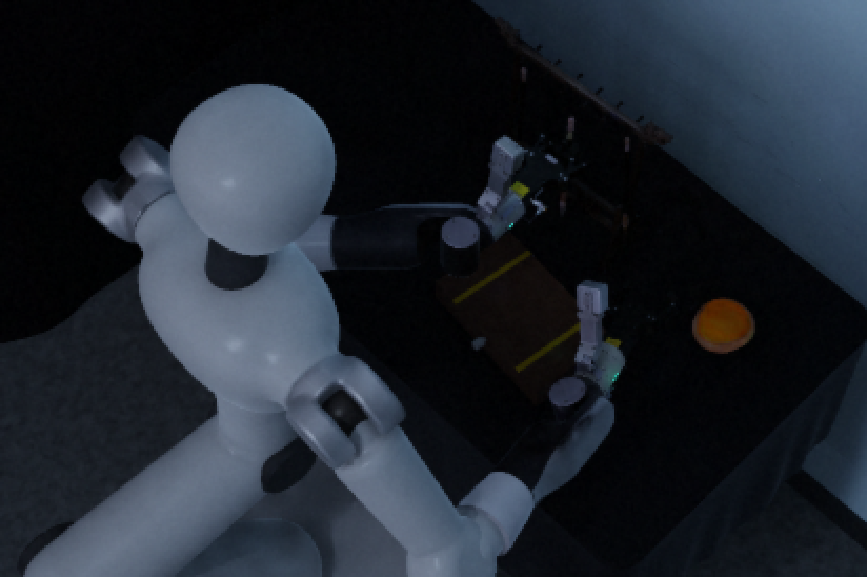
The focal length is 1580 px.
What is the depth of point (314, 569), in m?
2.771
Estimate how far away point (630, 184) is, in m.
2.513
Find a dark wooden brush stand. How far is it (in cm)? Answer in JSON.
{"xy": [598, 203], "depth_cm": 262.1}
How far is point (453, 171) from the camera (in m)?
2.768
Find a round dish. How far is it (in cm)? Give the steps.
Position in the image: (729, 335)
Opposite edges: (703, 305), (742, 345)
Size in pixels = sqrt((742 - 703)^2 + (345 - 305)^2) = 56 px
Real size: about 9.4 cm
Depth = focal length * real size / size in pixels = 1580 * 9.4 / 56 = 265.2 cm
